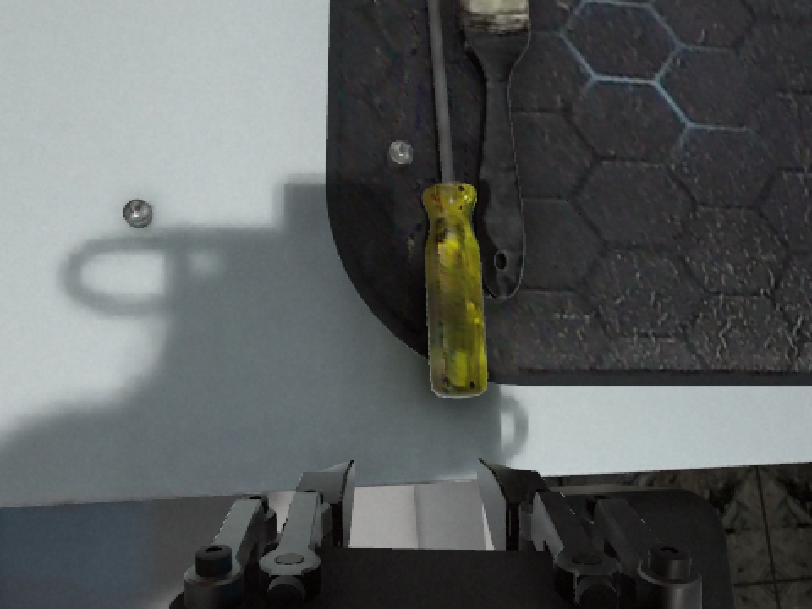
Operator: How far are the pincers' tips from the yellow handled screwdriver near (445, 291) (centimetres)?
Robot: Approximately 7.3 centimetres
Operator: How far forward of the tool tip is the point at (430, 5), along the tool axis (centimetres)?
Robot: Approximately 9.5 centimetres
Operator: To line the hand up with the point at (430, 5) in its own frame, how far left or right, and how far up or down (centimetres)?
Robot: Right: 0.9 centimetres, up: 18.1 centimetres
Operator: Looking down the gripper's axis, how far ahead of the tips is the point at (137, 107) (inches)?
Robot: Approximately 2.5 inches
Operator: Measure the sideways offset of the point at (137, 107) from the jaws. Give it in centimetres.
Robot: Left: 11.3 centimetres
